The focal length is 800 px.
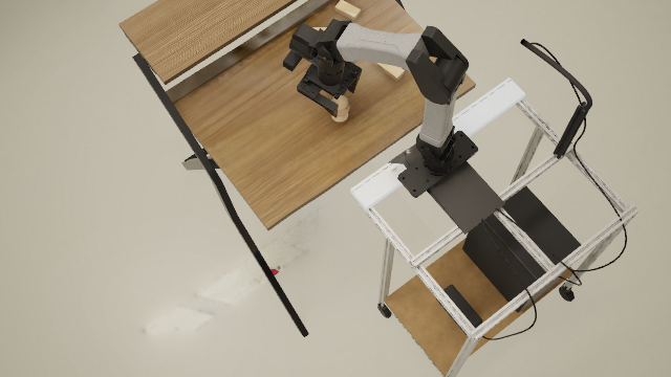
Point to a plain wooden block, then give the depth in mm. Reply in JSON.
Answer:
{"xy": [344, 8], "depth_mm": 2064}

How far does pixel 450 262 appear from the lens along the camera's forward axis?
2.375 metres

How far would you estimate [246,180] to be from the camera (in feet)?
6.213

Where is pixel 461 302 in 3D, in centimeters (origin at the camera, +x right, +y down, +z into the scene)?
(36.1, 32.5, 228.8)

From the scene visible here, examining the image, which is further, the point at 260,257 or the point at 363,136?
the point at 260,257

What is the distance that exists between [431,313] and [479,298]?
0.148 m

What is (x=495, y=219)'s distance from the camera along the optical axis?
2104mm

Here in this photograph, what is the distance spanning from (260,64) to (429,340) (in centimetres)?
91.6

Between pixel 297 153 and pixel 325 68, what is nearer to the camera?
pixel 325 68

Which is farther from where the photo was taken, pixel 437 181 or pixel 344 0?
pixel 344 0

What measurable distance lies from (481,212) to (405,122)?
289 mm

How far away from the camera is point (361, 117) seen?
195.3cm

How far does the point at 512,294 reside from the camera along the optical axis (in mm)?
2251

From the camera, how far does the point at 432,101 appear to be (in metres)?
1.567

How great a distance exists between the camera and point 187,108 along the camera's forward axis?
1975mm

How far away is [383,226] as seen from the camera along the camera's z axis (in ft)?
6.174

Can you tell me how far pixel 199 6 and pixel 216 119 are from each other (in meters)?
0.275

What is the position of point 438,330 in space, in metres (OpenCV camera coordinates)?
(0.296, 0.407, 2.295)
